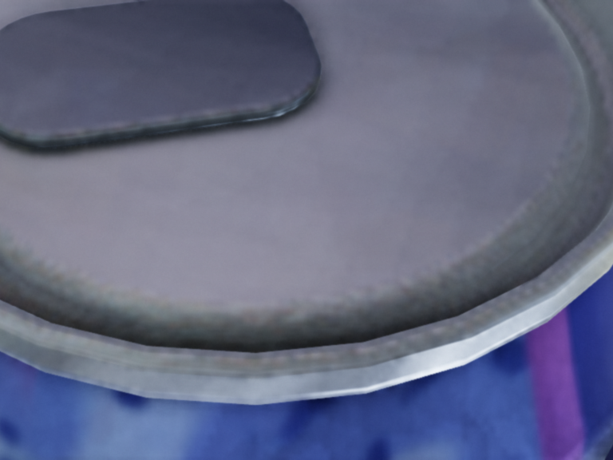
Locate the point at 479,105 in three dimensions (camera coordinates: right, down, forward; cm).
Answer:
(1.2, -0.8, 6.1)

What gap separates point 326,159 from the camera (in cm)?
5.7

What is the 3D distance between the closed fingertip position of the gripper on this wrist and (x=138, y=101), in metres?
0.047

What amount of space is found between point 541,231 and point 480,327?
0.040 feet

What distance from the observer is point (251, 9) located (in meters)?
0.066

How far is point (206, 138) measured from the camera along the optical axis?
58mm

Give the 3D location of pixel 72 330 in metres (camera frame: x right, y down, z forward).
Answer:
(-0.012, 0.005, 0.044)

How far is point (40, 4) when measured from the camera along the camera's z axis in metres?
0.068

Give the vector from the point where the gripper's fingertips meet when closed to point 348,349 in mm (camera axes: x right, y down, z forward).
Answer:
(6, -7, -56)

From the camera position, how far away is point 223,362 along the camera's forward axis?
0.043 meters

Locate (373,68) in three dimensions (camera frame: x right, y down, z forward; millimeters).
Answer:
(5, -11, 63)

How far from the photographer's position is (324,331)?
0.049 metres

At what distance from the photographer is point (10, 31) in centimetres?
6.3

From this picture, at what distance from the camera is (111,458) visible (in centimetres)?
4.9

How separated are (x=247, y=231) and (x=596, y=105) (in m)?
0.028

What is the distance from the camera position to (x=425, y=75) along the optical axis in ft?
0.206

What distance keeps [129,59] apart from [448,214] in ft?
0.080

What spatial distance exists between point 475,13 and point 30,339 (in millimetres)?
42

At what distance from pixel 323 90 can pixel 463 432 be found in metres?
0.025
